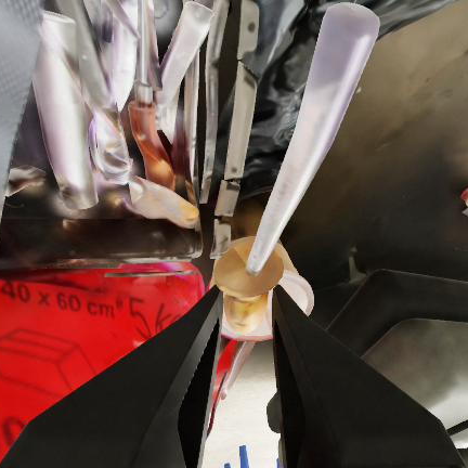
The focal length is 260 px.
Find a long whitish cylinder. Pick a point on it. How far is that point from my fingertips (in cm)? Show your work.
Where the fingertips would meet: at (247, 295), depth: about 11.5 cm
Long whitish cylinder: at (73, 150), depth: about 16.3 cm
Forward = object depth - fingertip depth = 16.3 - 11.5 = 4.8 cm
Right of the fingertips: about -11.4 cm
Down from the fingertips: about -8.1 cm
Distance = sqrt(forward^2 + right^2 + down^2) = sqrt(4.8^2 + (-11.4)^2 + (-8.1)^2) = 14.8 cm
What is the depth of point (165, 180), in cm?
20.7
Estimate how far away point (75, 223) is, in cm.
25.0
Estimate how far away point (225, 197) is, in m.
0.198
